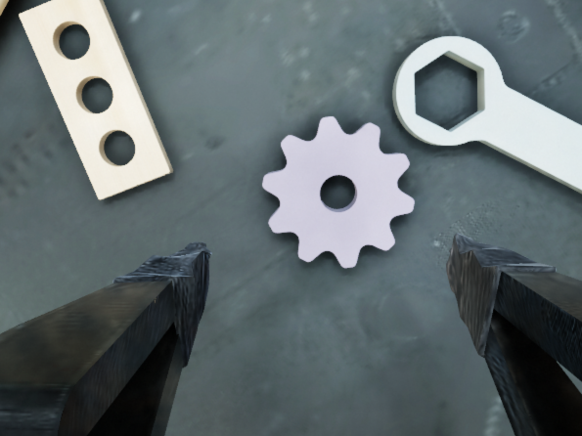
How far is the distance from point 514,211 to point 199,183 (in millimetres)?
119

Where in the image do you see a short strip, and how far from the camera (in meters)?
(54, 15), 0.200 meters

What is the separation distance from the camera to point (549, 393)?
0.11m

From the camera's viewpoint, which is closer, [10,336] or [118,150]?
[10,336]

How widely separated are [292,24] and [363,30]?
25 mm

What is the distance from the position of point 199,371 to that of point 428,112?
0.13 meters

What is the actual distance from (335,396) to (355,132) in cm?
10.3

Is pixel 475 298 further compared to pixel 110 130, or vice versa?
pixel 110 130

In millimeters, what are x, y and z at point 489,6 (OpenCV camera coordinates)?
(71, -76, 200)

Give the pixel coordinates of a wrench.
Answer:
(505, 133)

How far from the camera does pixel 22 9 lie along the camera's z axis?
8.10 inches

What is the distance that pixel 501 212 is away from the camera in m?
0.21

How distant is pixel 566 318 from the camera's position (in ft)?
0.31

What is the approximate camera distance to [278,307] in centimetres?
21.8

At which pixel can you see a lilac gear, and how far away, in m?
[330,226], 0.203 m

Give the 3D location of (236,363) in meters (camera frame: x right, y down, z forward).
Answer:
(-0.021, 0.057, 0.221)

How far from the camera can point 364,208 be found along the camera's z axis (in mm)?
201

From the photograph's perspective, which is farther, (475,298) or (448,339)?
(448,339)

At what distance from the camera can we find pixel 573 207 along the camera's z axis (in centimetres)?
20.9

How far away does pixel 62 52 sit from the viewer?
20.7 centimetres
